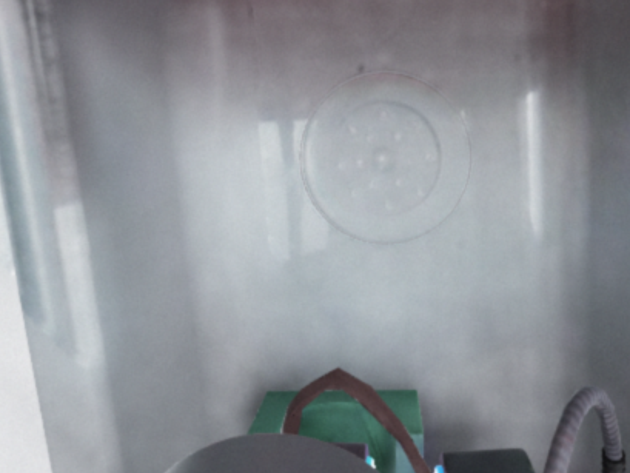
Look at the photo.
Is the spot at <559, 370> nearer than 9 cm to the camera or not? True or false? false
I need the depth offset of the spot at <476, 65> relative to the spot at <626, 207>, please. [centimeters] 3.0 cm
How far apart are the spot at <541, 136> and the spot at <125, 110> in real space, point to point? [centimeters] 13.6 cm
Check whether the distance from the camera to the spot at <247, 401> is below 8 cm. True or false? false
what is distance of the spot at <125, 110> to the camera
[centimeters] 13.5 cm
Find the distance between the spot at <541, 136> and the camera. [centimeters] 15.3 cm
Between the spot at <559, 370> and the spot at <524, 193>, what's the distance? [centimeters] 7.0 cm
